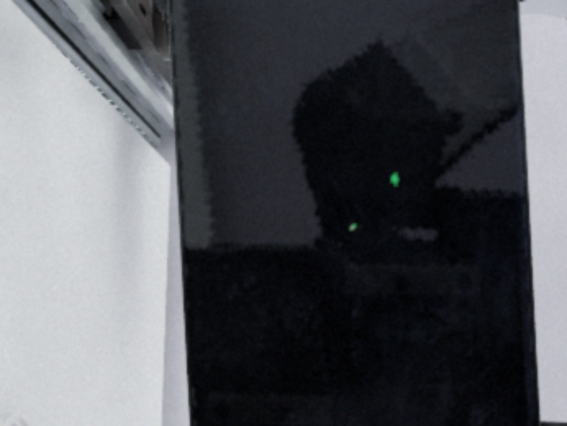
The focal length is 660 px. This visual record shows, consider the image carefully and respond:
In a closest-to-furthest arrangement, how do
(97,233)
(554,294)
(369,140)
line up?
(369,140) → (97,233) → (554,294)

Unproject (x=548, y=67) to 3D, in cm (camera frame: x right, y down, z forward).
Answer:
(29.8, -16.3, 70.8)

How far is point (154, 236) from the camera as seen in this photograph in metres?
0.643

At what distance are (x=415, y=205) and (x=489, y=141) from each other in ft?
0.064

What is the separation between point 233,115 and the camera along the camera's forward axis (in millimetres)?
133

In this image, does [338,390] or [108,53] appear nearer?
[338,390]

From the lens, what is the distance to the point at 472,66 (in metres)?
0.127

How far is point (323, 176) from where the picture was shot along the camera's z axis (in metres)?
0.132

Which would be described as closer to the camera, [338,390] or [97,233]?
[338,390]

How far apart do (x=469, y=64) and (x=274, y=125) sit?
4.1cm

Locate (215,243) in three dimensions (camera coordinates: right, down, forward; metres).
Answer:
(-0.014, 0.006, 0.136)

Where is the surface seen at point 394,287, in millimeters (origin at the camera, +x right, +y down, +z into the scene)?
(22, 15, 133)

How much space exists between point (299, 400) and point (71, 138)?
0.357m

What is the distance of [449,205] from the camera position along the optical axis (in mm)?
130

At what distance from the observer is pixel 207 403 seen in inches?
5.48

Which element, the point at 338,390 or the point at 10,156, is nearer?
the point at 338,390

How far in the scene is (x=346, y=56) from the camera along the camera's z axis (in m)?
0.129

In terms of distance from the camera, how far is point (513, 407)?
0.132 metres

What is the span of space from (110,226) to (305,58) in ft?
1.374

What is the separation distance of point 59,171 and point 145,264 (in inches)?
7.63

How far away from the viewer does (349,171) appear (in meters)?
0.132

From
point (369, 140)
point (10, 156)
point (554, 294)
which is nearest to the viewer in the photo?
point (369, 140)

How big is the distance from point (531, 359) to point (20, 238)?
1.043 feet
